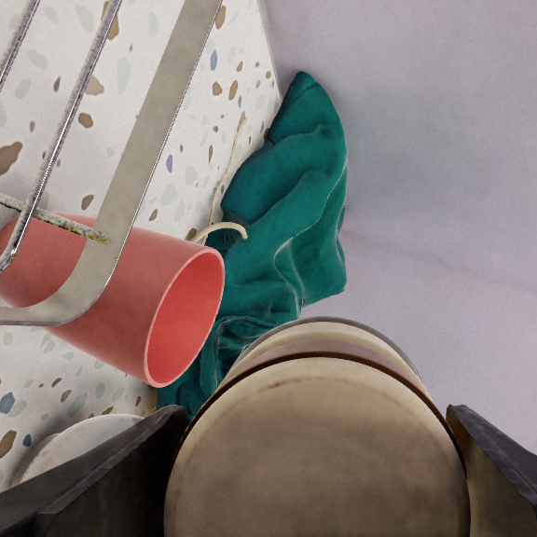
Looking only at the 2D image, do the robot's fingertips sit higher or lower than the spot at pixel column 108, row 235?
The robot's fingertips are lower in the 2D image.
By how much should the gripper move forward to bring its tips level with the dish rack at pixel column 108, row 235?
Something like 6.9 centimetres.
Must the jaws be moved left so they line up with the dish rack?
yes
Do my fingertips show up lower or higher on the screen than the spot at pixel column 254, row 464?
The fingertips are higher in the picture.
